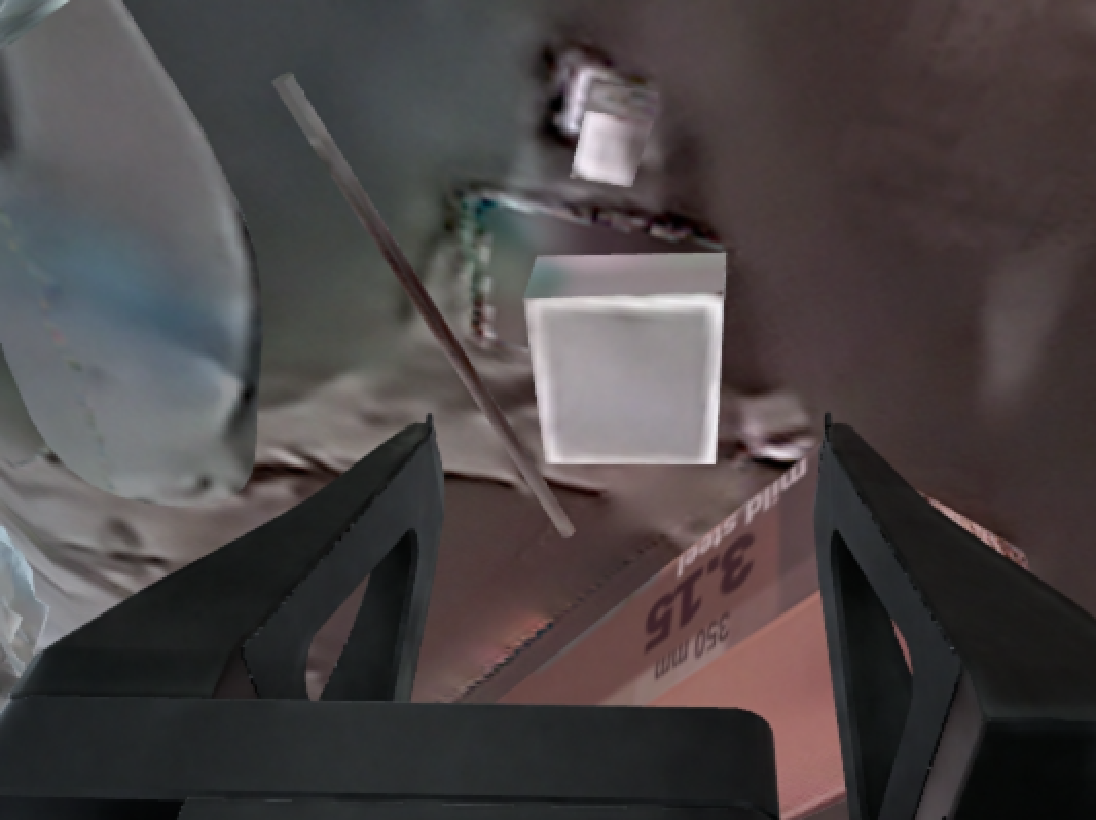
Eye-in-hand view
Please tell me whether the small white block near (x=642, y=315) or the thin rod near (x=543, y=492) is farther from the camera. the thin rod
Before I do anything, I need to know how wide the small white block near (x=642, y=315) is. approximately 1.4 inches
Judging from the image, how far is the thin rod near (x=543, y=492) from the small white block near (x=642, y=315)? approximately 2.7 inches
